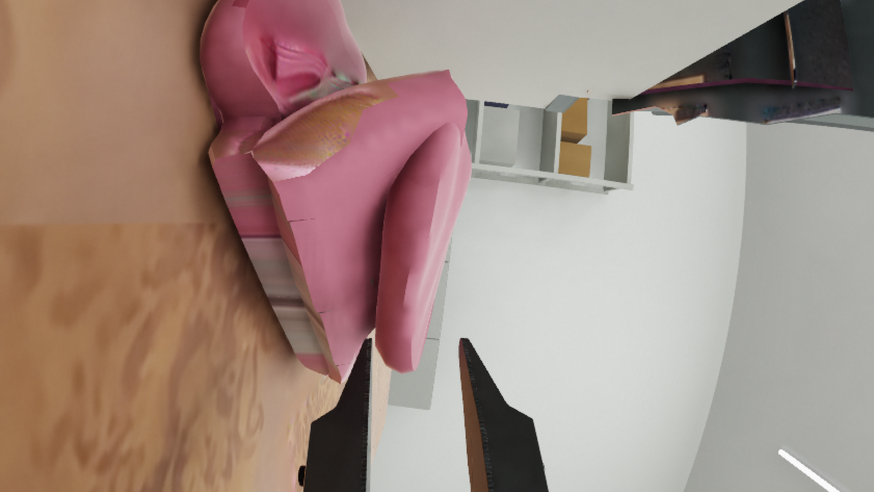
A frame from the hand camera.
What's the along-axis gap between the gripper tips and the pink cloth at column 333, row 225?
0.7 cm.
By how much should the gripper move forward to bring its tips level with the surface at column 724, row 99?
16.5 cm.
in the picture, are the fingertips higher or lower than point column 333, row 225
Lower.
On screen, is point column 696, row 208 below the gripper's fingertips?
Nope.
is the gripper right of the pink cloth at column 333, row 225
Yep.
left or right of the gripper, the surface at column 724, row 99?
Right.
